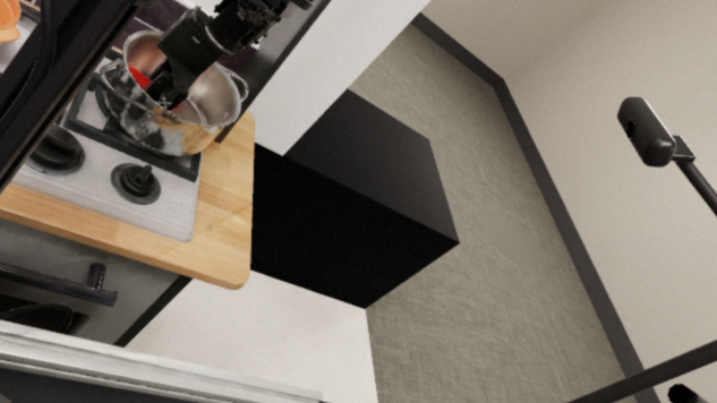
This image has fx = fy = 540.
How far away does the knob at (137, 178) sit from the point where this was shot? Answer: 51.4 cm
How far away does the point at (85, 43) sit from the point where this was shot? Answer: 20.0 cm
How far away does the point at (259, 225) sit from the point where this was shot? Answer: 123.6 cm
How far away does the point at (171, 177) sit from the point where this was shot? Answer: 57.0 cm
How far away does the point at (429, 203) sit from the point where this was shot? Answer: 139.4 cm
